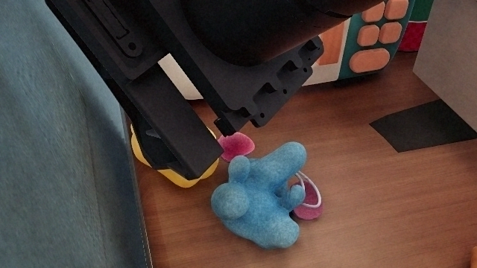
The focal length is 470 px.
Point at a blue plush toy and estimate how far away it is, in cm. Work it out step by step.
Pixel: (253, 188)
Edges: (262, 248), (273, 151)
Apparent size = √((273 − 262)² + (248 − 151)²) = 98 px
Physical size ≈ 5.6 cm
Depth = focal length × physical size / apparent size = 470 × 5.6 / 98 = 26.9 cm
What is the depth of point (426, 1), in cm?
42.5
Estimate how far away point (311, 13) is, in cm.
15.8
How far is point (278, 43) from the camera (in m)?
0.180
